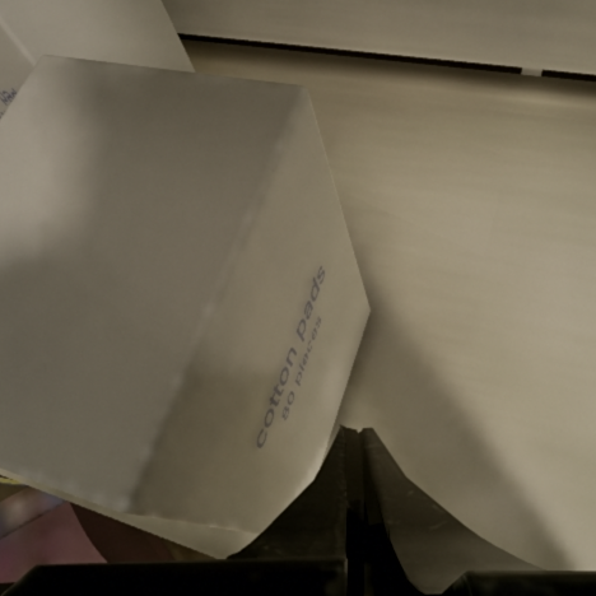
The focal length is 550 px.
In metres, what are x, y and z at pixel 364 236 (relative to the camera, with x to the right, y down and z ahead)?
(0.036, -0.033, 0.295)

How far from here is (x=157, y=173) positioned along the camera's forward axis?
0.484 feet

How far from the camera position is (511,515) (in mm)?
218

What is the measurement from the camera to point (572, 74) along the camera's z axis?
30.7 centimetres

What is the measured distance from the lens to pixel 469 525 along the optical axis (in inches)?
8.68

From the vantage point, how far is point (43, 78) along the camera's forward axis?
173 mm

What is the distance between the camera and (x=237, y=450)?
155 mm

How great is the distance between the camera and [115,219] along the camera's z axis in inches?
5.66

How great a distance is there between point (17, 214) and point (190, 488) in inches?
3.36

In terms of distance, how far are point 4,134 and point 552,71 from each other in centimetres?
28.4

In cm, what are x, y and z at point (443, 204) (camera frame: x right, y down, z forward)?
(7.9, -5.0, 29.2)

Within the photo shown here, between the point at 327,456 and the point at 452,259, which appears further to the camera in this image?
the point at 452,259

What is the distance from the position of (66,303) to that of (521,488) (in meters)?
0.19

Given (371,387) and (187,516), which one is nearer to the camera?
(187,516)

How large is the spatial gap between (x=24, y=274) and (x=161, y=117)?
55mm

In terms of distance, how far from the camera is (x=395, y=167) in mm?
310

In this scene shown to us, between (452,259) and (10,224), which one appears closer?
(10,224)
